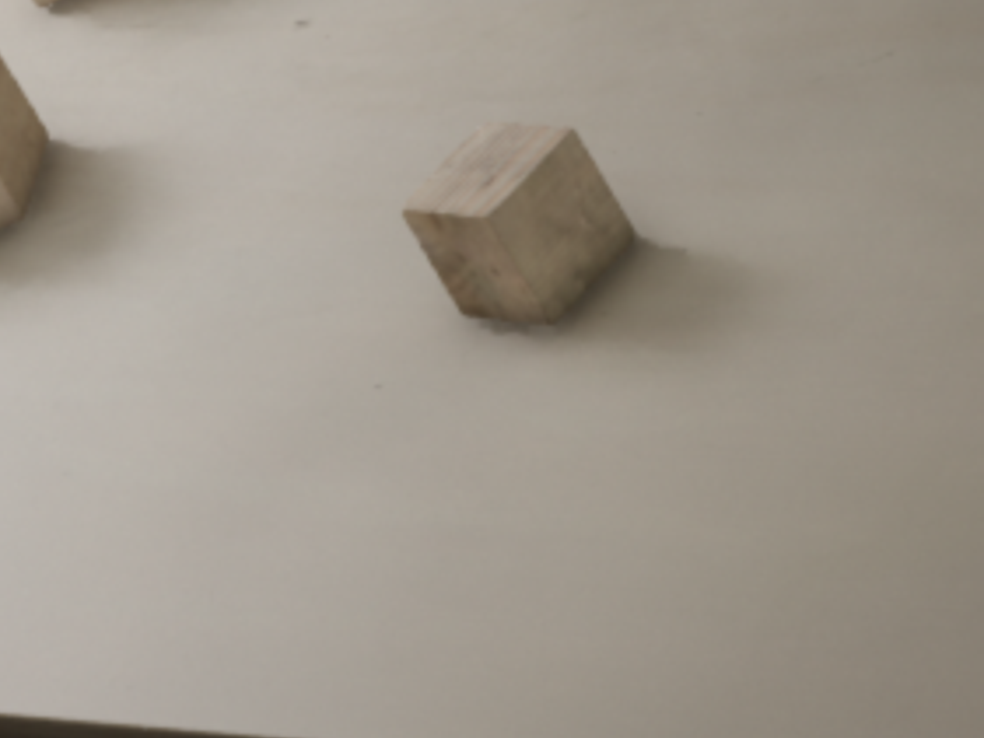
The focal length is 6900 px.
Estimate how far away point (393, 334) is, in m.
2.436
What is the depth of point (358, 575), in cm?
231.2
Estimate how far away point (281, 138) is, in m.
2.607
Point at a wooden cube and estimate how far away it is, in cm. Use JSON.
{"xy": [534, 253], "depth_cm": 237.4}
